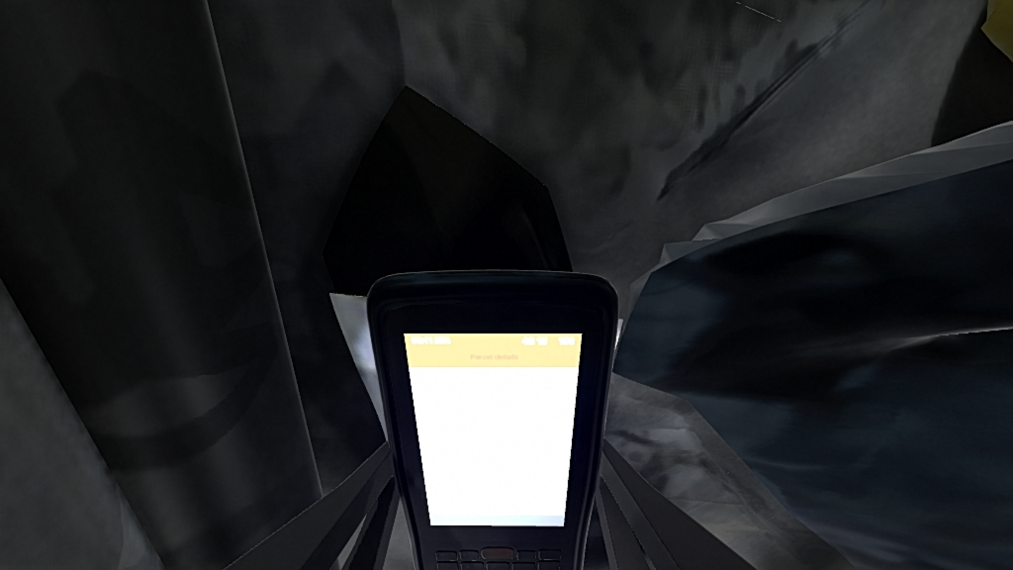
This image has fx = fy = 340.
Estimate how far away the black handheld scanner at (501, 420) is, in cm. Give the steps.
Actual size: about 7.2 cm
Opposite edges: (385, 420), (606, 420)
Size in pixels = 606 - 385 = 221 px
Distance = focal length * actual size / size in pixels = 340 * 7.2 / 221 = 11.1 cm
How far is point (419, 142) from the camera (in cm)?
15.1
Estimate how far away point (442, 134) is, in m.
0.151
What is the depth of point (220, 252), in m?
0.113
